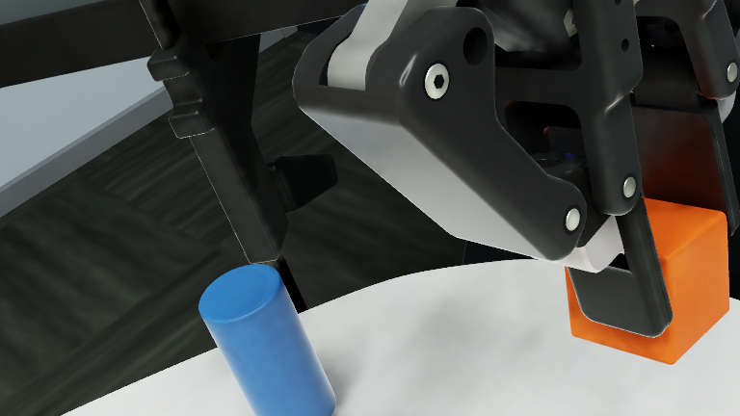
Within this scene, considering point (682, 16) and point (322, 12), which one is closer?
point (682, 16)

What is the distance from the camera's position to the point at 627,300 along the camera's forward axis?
21.7 centimetres

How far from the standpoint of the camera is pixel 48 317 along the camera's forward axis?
1.883 m

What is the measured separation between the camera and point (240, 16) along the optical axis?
34.7cm

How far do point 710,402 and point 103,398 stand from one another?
0.767 ft

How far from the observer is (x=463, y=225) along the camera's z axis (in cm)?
18.5

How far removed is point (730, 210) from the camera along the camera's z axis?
9.10 inches

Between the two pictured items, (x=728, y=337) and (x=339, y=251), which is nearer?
(x=728, y=337)

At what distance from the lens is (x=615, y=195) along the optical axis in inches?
7.47

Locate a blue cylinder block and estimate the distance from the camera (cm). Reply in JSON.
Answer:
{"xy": [274, 343], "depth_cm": 31.7}

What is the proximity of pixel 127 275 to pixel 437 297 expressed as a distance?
1.621 m

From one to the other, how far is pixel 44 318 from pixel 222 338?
5.522ft

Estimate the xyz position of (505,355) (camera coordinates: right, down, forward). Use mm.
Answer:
(48, 52, 344)

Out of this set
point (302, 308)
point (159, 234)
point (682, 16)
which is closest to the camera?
point (682, 16)

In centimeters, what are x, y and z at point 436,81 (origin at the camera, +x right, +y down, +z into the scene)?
(1.0, -1.9, 14.8)

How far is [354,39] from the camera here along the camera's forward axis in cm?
15.8

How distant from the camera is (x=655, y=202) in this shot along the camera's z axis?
0.796 feet

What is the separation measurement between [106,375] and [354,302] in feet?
4.526
